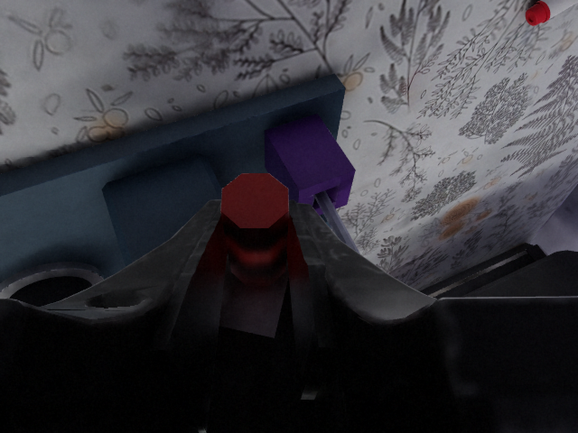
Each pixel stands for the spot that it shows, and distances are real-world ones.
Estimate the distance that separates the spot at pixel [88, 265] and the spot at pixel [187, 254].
14.5 centimeters.
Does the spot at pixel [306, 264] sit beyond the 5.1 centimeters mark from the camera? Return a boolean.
True
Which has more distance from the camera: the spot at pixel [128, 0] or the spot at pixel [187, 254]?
The spot at pixel [128, 0].
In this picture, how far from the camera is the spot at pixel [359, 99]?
23.1 centimeters.
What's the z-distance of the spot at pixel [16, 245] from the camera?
19.0 centimeters.
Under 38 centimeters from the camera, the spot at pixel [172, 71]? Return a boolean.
True
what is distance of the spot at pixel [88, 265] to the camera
22.1 centimeters.
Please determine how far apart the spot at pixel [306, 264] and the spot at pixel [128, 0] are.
10.4 centimeters.
